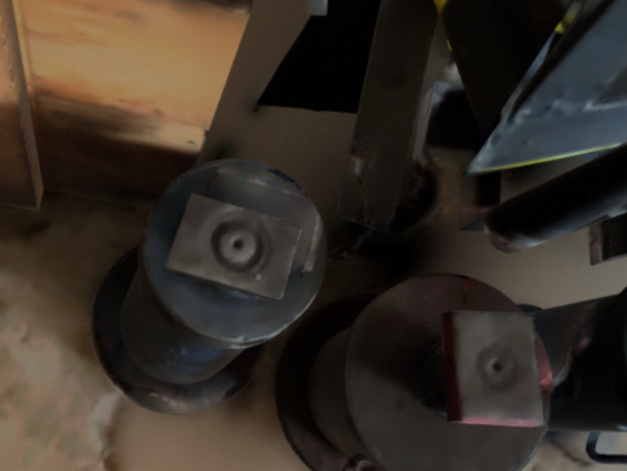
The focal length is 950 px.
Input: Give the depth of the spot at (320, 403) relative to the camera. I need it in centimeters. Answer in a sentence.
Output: The depth is 71.4 cm.
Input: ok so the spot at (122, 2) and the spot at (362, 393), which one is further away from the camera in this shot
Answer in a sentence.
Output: The spot at (362, 393) sits farther back.
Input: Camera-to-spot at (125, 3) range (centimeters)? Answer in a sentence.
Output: It's roughly 43.9 cm from the lens.
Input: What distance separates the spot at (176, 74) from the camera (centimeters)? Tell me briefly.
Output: Estimated at 51.0 cm.
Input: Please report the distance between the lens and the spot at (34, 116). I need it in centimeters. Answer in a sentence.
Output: The camera is 60.7 cm from the spot at (34, 116).
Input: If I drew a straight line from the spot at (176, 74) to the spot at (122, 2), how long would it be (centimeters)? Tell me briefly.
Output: Around 7.7 cm.
